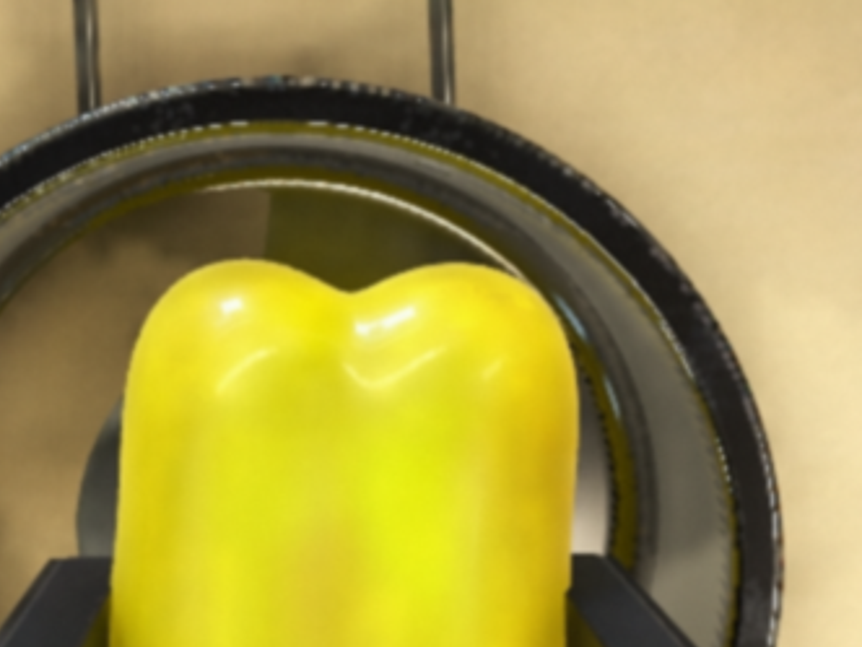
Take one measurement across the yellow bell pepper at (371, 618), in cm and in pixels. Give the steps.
Actual span ~ 3.6 cm
Opposite edges: (109, 618), (566, 618)
Span in the image = 566 - 109 = 457 px
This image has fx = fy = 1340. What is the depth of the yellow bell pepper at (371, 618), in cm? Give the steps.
Depth = focal length * actual span / span in the image = 1340 * 3.6 / 457 = 10.6 cm
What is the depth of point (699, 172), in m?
0.155
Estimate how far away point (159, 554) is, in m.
0.103
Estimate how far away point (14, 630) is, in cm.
10.0
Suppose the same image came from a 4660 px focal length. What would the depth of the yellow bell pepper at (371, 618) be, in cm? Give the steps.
Depth = focal length * actual span / span in the image = 4660 * 3.6 / 457 = 36.7 cm
